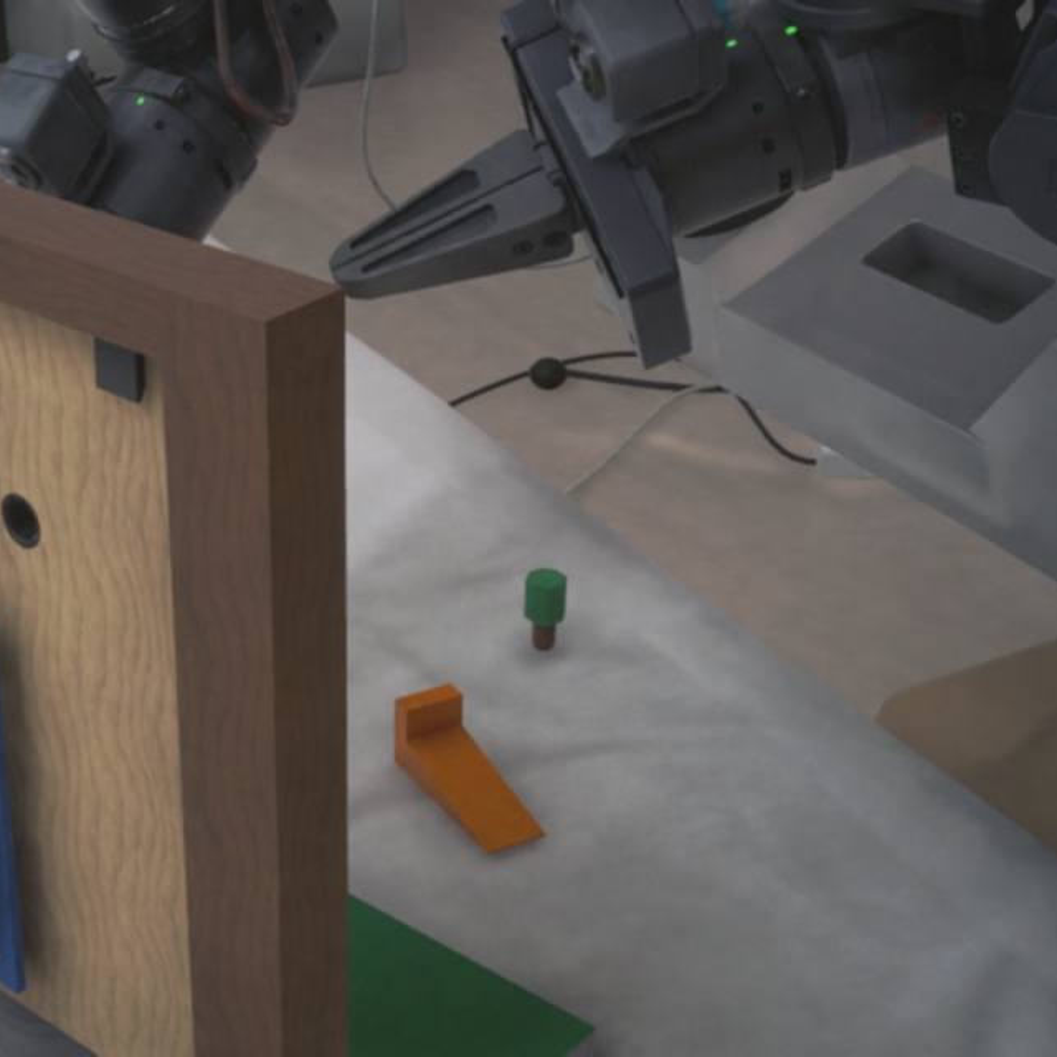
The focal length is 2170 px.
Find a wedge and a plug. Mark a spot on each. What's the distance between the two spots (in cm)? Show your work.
Wedge: at (433, 727), depth ~ 86.8 cm
Plug: at (540, 605), depth ~ 93.8 cm
Offset in the image plane ~ 7.1 cm
Depth offset = 93.8 - 86.8 = 7.0 cm
Straight-line distance = sqrt(offset in the image plane**2 + depth offset**2) = sqrt(7.1**2 + 7.0**2) = 10.0 cm
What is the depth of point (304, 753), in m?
0.564
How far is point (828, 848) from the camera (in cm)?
82.3
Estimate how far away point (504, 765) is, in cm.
87.5
